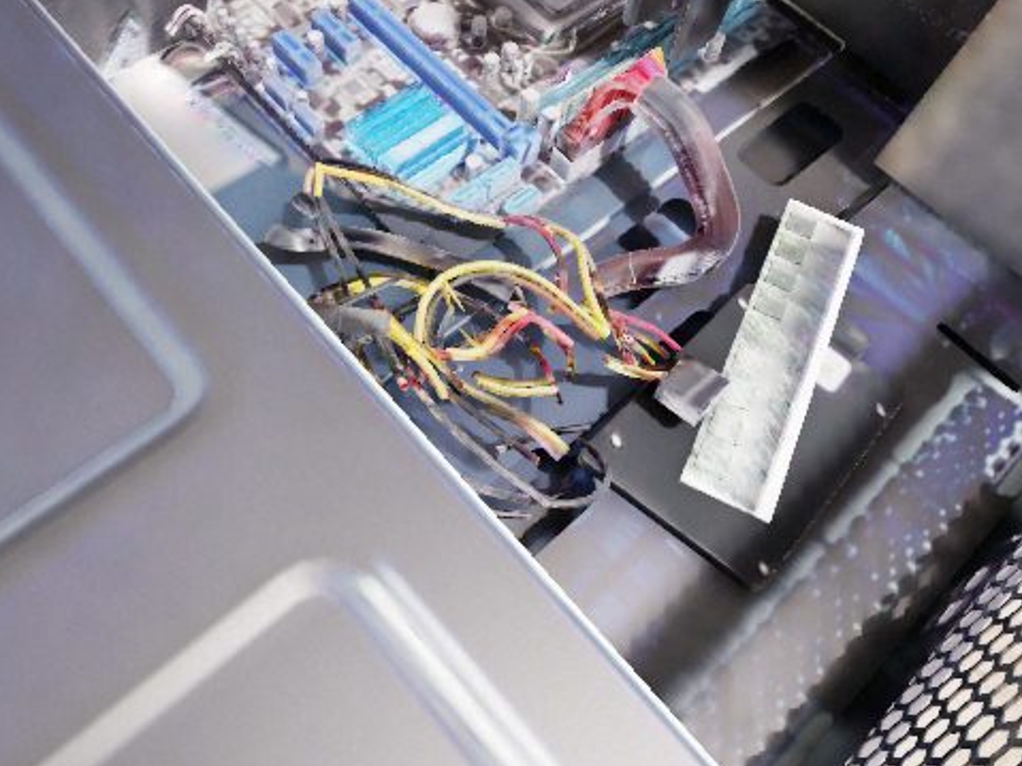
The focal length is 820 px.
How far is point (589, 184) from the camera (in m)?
0.342
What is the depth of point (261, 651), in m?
0.097
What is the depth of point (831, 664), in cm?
25.7
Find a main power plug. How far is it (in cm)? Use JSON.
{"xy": [598, 122], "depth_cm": 30.9}
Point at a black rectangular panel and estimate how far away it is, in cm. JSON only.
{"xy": [728, 538], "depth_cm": 26.4}
